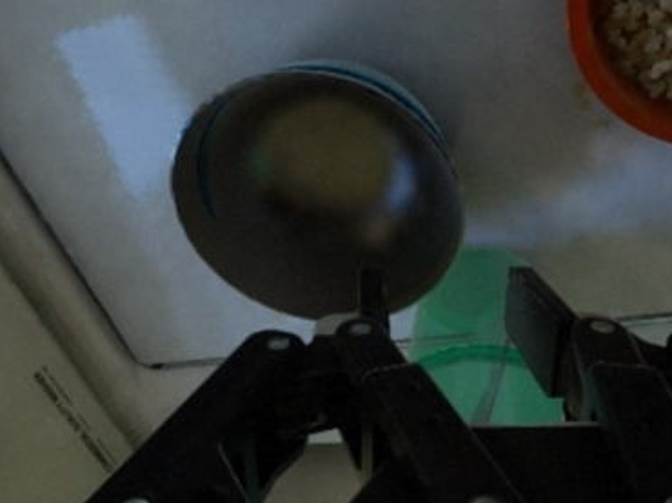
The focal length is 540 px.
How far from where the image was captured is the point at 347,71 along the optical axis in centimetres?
19.1

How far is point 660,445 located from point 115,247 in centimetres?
30.7

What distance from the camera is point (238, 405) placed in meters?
0.099

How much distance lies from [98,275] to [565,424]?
0.313 metres

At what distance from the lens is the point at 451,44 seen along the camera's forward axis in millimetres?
221

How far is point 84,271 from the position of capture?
347mm

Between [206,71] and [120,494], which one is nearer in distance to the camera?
[120,494]

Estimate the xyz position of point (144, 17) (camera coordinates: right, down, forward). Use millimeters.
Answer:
(-87, -106, 237)

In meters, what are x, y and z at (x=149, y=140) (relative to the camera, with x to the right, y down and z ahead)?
(-0.097, -0.058, 0.275)

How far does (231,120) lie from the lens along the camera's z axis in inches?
9.03

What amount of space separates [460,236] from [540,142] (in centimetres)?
7.3

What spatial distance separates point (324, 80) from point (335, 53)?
20 mm

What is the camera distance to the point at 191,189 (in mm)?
226

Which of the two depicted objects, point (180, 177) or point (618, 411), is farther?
point (180, 177)

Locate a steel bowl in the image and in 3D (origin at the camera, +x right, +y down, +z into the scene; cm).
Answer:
(335,189), at (-0.1, -3.1, 26.0)

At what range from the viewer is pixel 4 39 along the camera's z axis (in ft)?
0.849

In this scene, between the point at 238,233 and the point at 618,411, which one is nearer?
the point at 618,411

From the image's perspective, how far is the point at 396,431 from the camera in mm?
87
